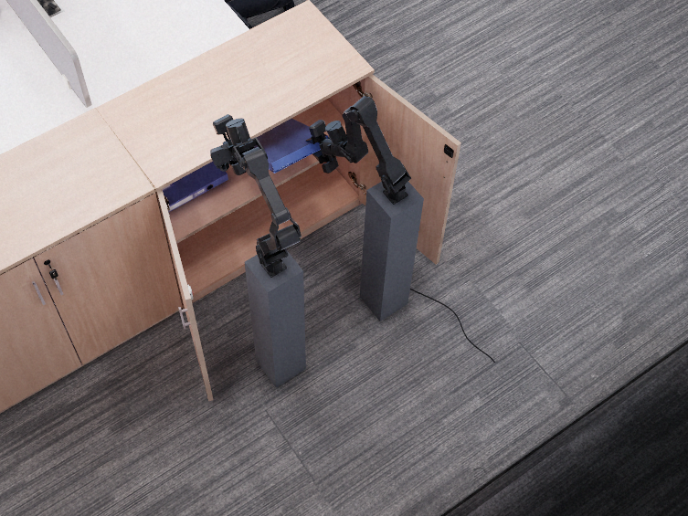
the camera and the cabinet door seen at column 180, row 272 more than 30 ft apart? Format: JSON
=> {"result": false}
From the camera, how far is the spot at column 542, row 39? Give it in feet. Format: JSON
=> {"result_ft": 16.6}
How far apart are the cabinet door seen at column 180, row 272 and the spot at column 106, row 75 in real space, point to point? Give it in feet. Format: JSON
=> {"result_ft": 3.2}
Is the gap between the camera and the spot at column 1, row 194 smaller than 30 ft? Format: JSON
=> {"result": true}
Along the viewing direction, how far away is the spot at column 209, row 401? Give it in feet. Format: JSON
=> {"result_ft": 13.5}
Quick one: depth of the spot at column 209, row 295? Give it in feet. Format: JSON
=> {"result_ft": 14.2}
need distance the spot at column 542, row 39 to the spot at column 249, row 288
Give it in feet. Format: JSON
=> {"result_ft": 7.2}
